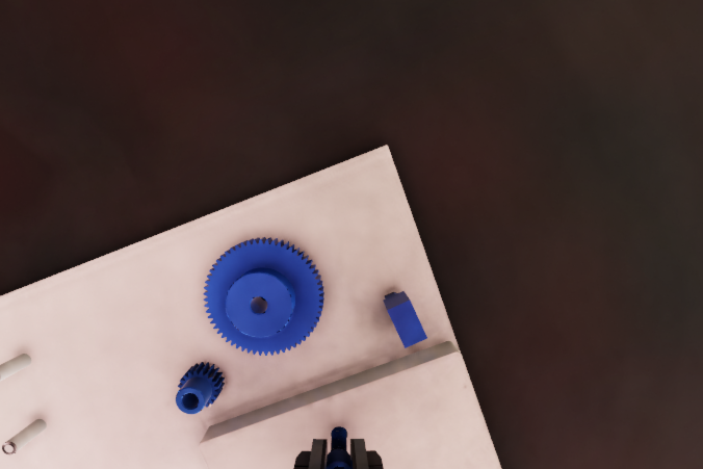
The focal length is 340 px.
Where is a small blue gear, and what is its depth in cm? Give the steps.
Location: (194, 388)
Opposite edges: (183, 376), (214, 400)
Apparent span = √((214 - 183)² + (400 - 376)²) = 39 px
True span ≈ 2.1 cm
Depth = focal length · true span / apparent span = 340 · 2.1 / 39 = 18.3 cm
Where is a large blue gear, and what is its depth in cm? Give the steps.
Location: (284, 303)
Opposite edges: (210, 318), (319, 274)
Apparent span = √((319 - 210)² + (318 - 274)²) = 118 px
True span ≈ 6.2 cm
Depth = focal length · true span / apparent span = 340 · 6.2 / 118 = 17.9 cm
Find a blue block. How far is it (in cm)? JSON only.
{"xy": [411, 331], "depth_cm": 16.4}
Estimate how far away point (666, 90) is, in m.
0.180
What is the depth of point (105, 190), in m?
0.187
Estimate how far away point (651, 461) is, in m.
0.211
